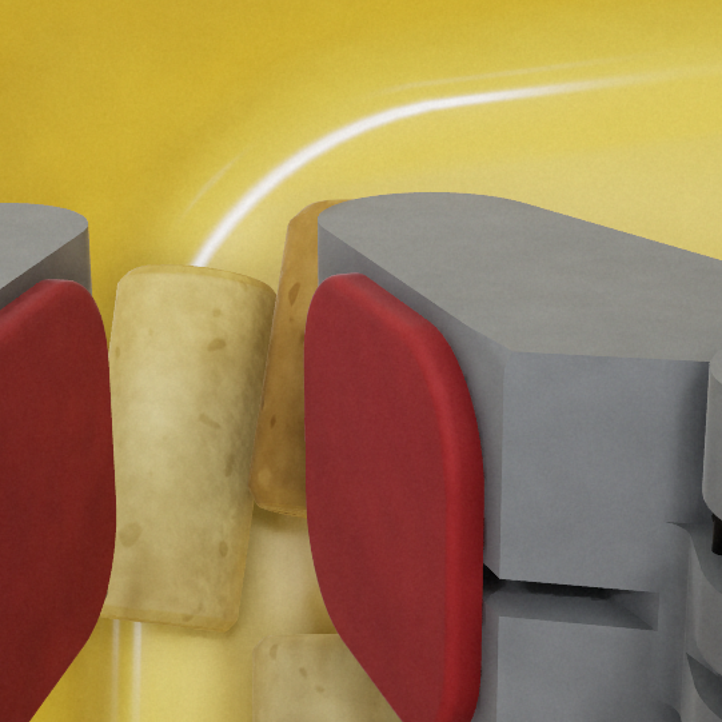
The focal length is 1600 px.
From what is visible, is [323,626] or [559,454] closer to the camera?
[559,454]

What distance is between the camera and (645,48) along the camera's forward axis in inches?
7.53

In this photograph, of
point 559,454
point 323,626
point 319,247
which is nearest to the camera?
point 559,454

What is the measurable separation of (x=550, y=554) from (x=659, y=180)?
93mm

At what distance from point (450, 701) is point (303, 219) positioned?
7.9 centimetres

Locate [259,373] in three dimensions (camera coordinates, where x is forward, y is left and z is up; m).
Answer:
(0.184, 0.012, -0.001)

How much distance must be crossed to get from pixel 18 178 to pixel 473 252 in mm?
76

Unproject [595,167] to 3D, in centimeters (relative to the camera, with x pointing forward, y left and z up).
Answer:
(19.1, -2.8, 2.3)

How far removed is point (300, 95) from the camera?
0.20 meters

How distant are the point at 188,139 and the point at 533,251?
0.281 feet

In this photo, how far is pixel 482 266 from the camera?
4.70 inches

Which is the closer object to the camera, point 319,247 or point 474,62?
point 319,247

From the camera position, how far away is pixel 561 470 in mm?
103

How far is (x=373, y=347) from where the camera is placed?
116 mm

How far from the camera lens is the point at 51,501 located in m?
0.12

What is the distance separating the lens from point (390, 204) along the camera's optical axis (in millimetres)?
138

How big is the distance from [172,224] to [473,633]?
0.10 metres

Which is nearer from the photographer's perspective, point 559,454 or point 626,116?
point 559,454

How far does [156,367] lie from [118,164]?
0.03 metres

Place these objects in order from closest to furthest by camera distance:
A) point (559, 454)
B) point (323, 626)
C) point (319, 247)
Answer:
point (559, 454) → point (319, 247) → point (323, 626)

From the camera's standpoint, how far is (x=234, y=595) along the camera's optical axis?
0.595 feet

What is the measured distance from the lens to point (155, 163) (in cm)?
19.8

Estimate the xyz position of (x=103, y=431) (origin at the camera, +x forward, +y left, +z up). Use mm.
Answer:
(131, 21, -6)
